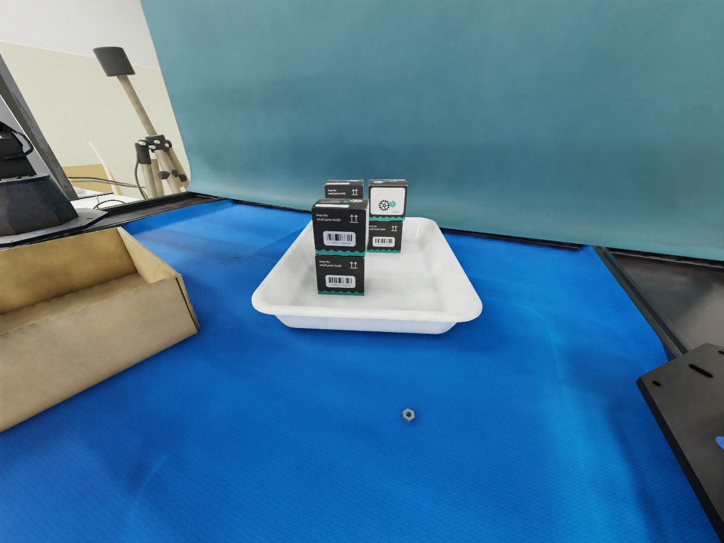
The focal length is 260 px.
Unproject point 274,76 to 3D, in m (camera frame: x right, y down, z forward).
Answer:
(-0.188, -0.420, 0.553)

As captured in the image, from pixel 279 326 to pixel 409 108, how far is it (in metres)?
0.448

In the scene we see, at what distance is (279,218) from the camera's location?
0.621m

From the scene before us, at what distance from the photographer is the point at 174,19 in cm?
59.7

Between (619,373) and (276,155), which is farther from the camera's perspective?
(276,155)

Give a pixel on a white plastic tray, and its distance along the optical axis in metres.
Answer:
[405,302], 0.308 metres

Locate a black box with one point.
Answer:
(339, 235)

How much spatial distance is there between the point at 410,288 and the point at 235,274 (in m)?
0.254

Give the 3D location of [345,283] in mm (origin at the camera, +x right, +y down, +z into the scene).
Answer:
(-20, 15, 314)

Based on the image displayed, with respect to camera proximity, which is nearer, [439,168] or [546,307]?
[546,307]

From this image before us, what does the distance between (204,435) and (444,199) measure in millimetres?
500

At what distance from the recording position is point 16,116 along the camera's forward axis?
721 mm

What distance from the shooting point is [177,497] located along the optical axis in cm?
14.8

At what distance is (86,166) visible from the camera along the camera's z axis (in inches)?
52.83

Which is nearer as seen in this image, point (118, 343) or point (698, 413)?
point (698, 413)

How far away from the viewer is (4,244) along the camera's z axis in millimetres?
372

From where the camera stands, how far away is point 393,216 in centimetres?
40.3

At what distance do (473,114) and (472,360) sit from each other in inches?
16.23

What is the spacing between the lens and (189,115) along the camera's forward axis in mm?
704
